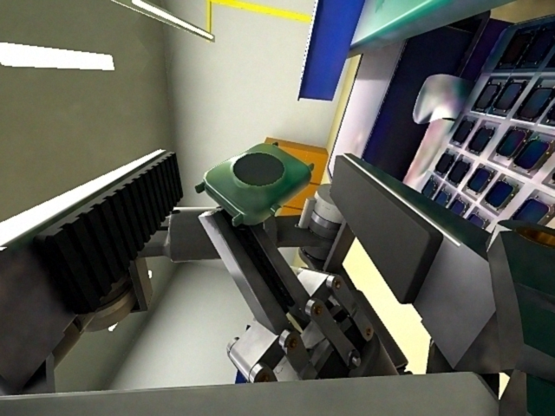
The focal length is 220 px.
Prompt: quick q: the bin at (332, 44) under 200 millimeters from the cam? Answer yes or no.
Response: No

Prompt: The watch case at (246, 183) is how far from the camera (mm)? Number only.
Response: 97

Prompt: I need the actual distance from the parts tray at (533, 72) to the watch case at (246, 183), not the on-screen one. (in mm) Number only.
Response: 584

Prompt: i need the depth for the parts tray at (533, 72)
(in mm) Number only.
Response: 382

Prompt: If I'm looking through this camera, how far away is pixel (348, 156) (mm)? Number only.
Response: 93

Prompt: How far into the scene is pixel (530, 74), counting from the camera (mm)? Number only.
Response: 387

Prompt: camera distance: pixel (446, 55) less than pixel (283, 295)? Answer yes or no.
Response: No

